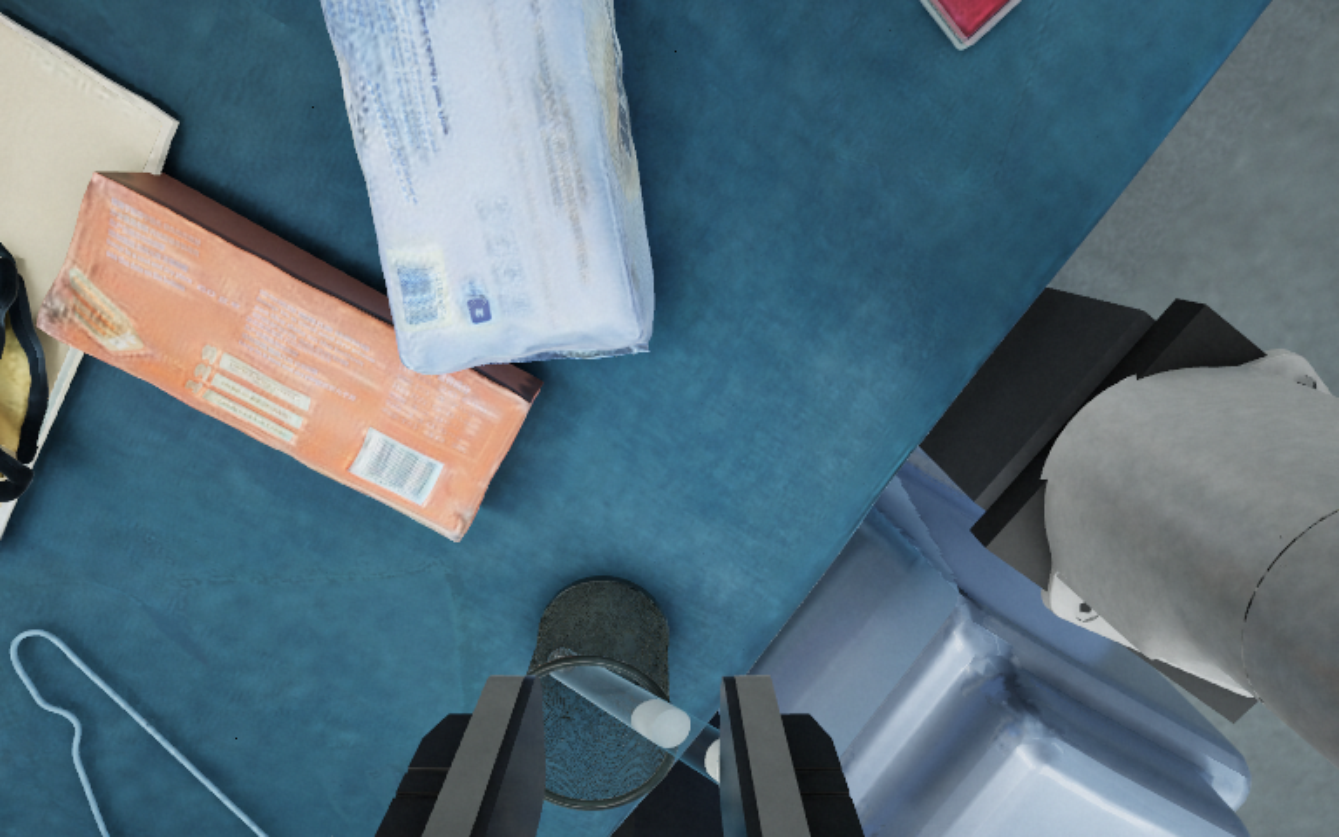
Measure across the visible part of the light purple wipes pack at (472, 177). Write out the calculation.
Actual size ≈ 11.8 cm
Opposite edges: (368, 192), (636, 154)
Size in pixels = √((636 - 368)² + (192 - 154)²) = 271 px
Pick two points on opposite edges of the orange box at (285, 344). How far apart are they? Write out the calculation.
Actual size ≈ 22.7 cm
Opposite edges: (72, 237), (505, 456)
Size in pixels = √((505 - 72)² + (456 - 237)²) = 485 px
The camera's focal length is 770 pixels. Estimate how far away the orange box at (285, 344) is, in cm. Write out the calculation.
Depth = focal length × actual size / size in pixels = 770 × 22.7 / 485 = 36.0 cm
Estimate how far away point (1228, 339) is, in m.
0.403
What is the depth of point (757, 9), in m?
0.381
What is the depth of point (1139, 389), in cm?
40.4
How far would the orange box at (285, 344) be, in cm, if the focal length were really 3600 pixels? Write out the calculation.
Depth = focal length × actual size / size in pixels = 3600 × 22.7 / 485 = 168.5 cm
